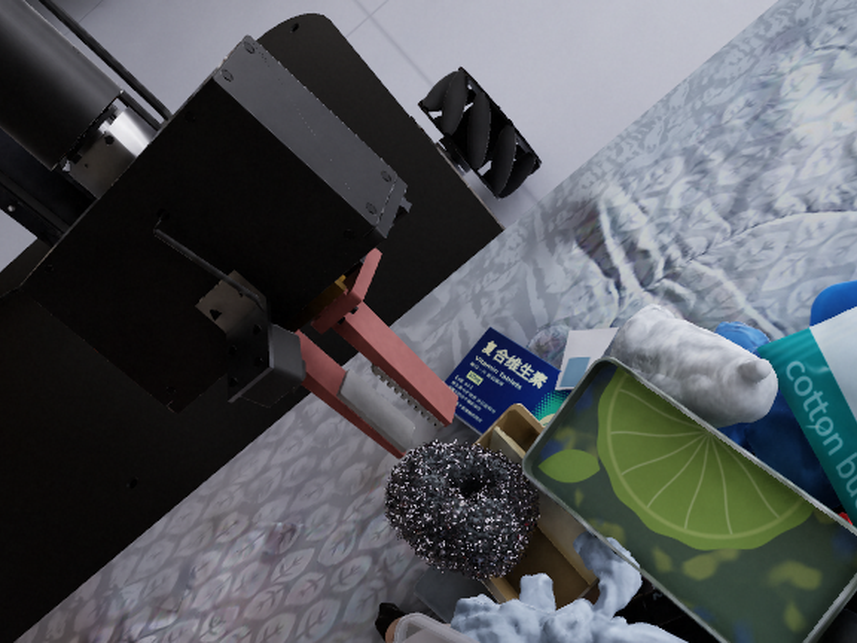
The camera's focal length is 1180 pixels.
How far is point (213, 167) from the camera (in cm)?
44.1
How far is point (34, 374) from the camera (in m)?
1.169
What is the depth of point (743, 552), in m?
0.489
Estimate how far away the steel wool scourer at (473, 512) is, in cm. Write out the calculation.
Physical span ≈ 7.0 cm
Edges: (388, 484), (531, 531)
Span in pixels = √((531 - 388)² + (531 - 484)²) = 151 px
Depth = focal length × physical span / span in pixels = 1180 × 7.0 / 151 = 54.7 cm
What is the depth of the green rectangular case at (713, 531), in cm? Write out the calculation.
Physical span ≈ 15.3 cm
Edges: (552, 416), (834, 618)
Span in pixels = √((834 - 552)² + (618 - 416)²) = 347 px
Depth = focal length × physical span / span in pixels = 1180 × 15.3 / 347 = 52.0 cm
